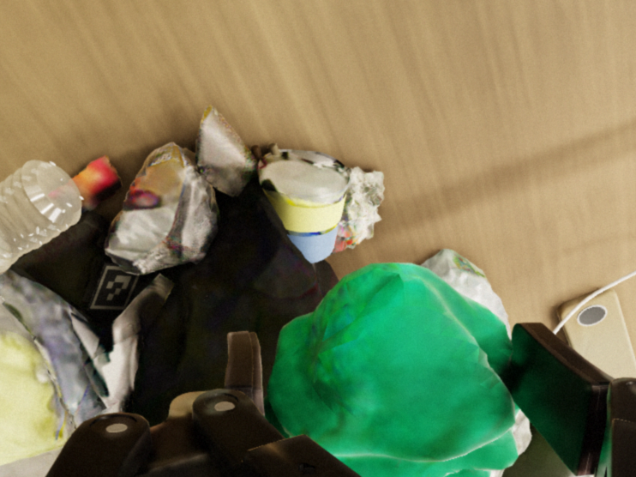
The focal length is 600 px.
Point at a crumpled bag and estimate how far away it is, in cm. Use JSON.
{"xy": [180, 190], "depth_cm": 46.3}
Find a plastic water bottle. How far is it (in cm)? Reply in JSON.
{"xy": [15, 216], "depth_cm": 45.4}
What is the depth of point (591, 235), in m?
0.56
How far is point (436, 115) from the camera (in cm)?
47.7
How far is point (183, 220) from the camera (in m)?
0.47
